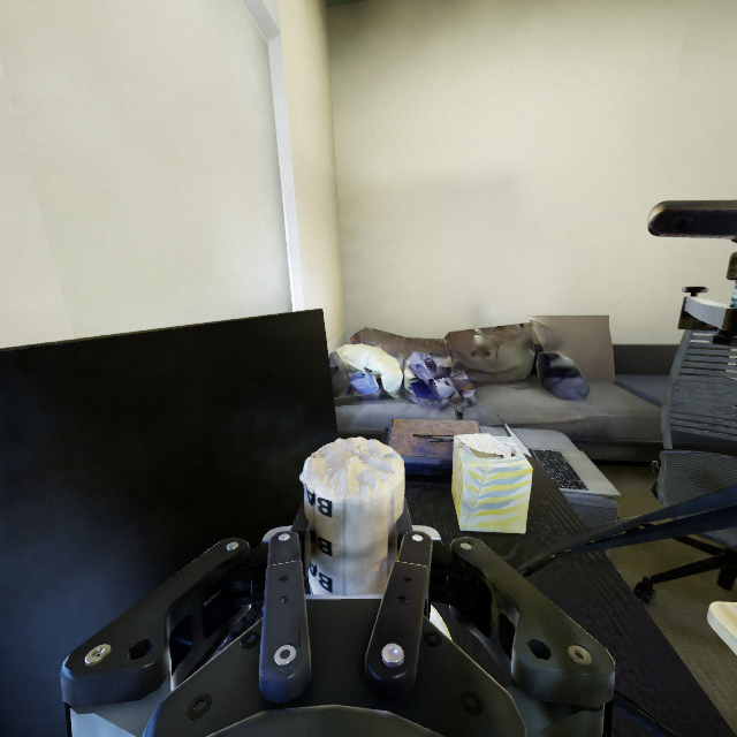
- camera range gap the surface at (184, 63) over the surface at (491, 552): 838 mm
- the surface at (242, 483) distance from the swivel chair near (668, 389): 1806 mm
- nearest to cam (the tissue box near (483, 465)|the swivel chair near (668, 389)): The tissue box
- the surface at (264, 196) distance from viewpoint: 1456 mm
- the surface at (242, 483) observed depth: 352 mm
